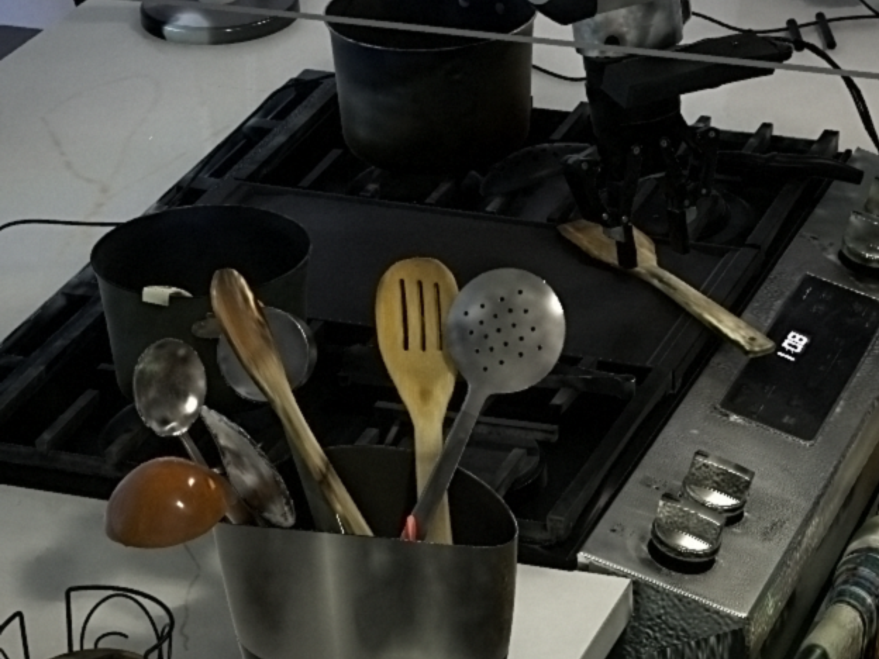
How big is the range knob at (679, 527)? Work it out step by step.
Real size ≈ 5.2 cm
Endpoints: (655, 519), (722, 542)
Size in the image = √((722 − 655)² + (542 − 519)²) = 71 px
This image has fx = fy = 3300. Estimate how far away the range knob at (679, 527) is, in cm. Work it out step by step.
Distance from the camera = focal length × real size / size in the image = 3300 × 5.2 / 71 = 241.7 cm
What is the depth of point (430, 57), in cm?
287.4
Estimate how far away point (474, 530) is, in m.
2.240
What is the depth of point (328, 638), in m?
2.192
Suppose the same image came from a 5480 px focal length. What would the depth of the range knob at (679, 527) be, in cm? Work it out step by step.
Distance from the camera = focal length × real size / size in the image = 5480 × 5.2 / 71 = 401.4 cm
